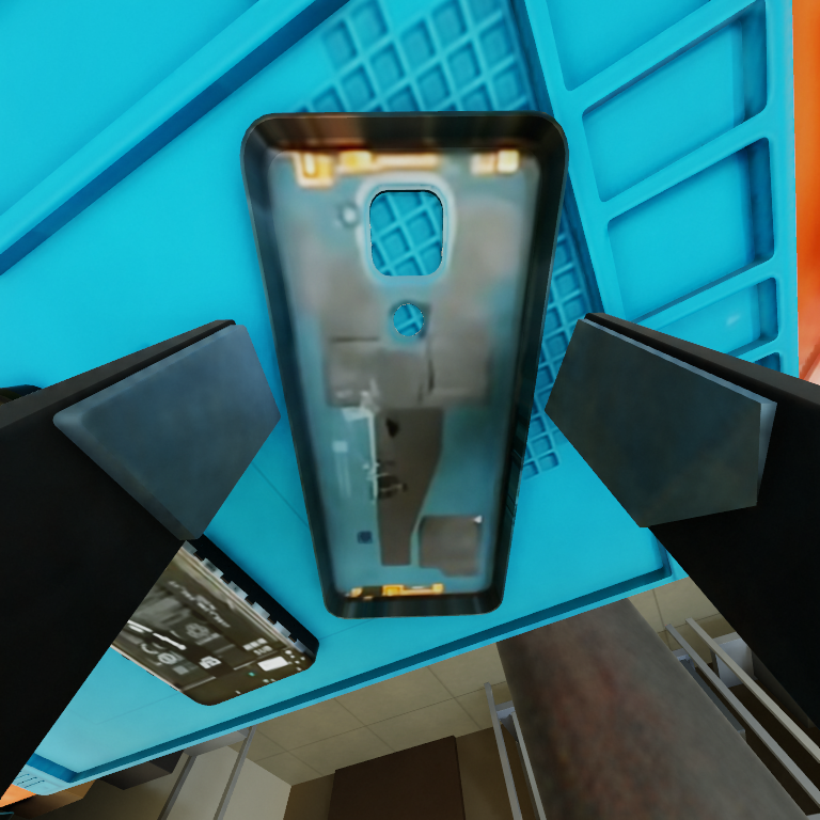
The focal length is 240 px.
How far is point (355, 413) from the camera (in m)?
0.084
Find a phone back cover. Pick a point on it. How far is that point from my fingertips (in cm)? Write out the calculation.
Where the fingertips would meet: at (412, 371), depth ≈ 6.9 cm
Phone back cover: at (392, 497), depth ≈ 9.5 cm
Forward = object depth - fingertip depth = 9.5 - 6.9 = 2.6 cm
Right of the fingertips ≈ -0.8 cm
Down from the fingertips ≈ 4.4 cm
Straight-line distance = √(forward² + right² + down²) = √(2.6² + (-0.8)² + 4.4²) = 5.2 cm
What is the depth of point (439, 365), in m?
0.079
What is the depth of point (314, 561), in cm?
10.7
